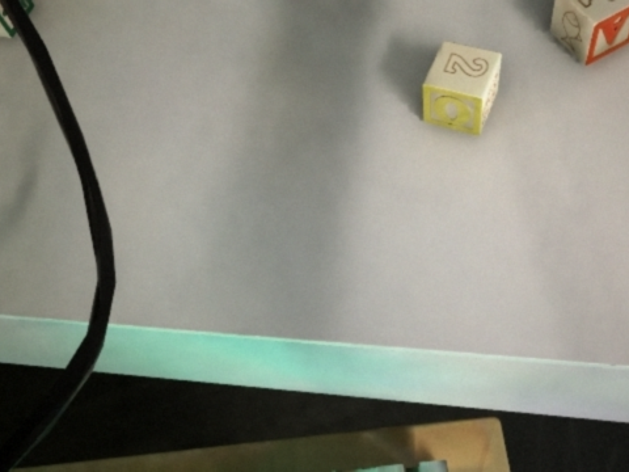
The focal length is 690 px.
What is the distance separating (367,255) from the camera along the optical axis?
1.075 ft

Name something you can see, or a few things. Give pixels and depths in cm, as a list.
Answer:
- wooden block (465, 81): 32.9 cm

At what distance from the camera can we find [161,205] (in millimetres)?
361

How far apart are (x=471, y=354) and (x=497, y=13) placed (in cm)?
20.2

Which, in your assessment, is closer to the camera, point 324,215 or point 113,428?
point 324,215

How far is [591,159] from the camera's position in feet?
1.091

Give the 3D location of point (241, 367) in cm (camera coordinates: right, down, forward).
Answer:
(-3.8, 6.9, 36.6)

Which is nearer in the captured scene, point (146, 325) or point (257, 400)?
point (146, 325)

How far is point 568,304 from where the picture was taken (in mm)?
300

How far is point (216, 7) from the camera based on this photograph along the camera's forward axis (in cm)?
42.7

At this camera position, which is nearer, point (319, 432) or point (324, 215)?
point (324, 215)

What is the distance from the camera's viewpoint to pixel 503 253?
316mm

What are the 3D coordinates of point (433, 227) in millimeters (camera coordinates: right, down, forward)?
(57, -4, 329)

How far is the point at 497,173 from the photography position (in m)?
0.337

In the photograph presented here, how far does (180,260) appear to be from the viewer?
0.344 metres

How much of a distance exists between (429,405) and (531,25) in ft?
3.491

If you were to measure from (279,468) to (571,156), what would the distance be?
0.801 feet
